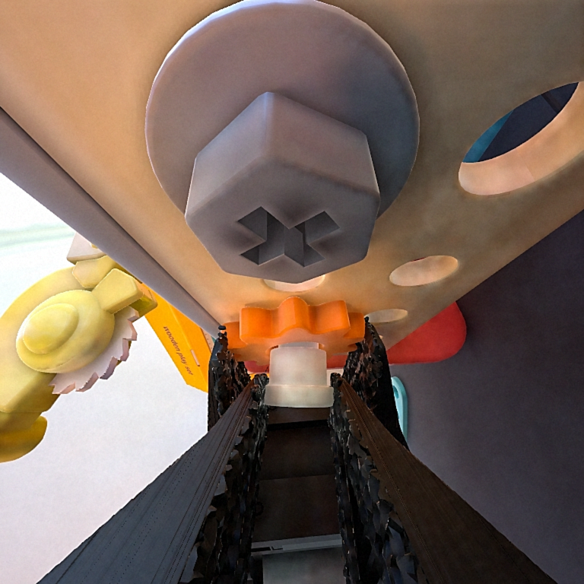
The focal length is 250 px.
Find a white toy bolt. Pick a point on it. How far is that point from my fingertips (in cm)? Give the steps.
Where the fingertips would meet: at (298, 387), depth ≈ 9.5 cm
White toy bolt: at (290, 377), depth ≈ 8.3 cm
Forward = object depth - fingertip depth = 8.3 - 9.5 = -1.2 cm
Right of the fingertips ≈ -0.3 cm
Down from the fingertips ≈ -0.7 cm
Straight-line distance = sqrt(forward^2 + right^2 + down^2) = sqrt((-1.2)^2 + (-0.3)^2 + (-0.7)^2) = 1.4 cm
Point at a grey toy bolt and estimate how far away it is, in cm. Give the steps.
Position in the image: (286, 94)
Opposite edges: (180, 210), (399, 59)
Apparent size = sqrt((399 - 180)^2 + (210 - 59)^2) = 266 px
Actual size ≈ 2.5 cm
Depth = focal length * actual size / apparent size = 250 * 2.5 / 266 = 2.3 cm
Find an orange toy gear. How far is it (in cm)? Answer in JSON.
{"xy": [292, 321], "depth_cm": 7.3}
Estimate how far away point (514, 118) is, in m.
0.12
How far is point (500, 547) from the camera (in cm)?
3.4
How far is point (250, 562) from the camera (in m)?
0.17
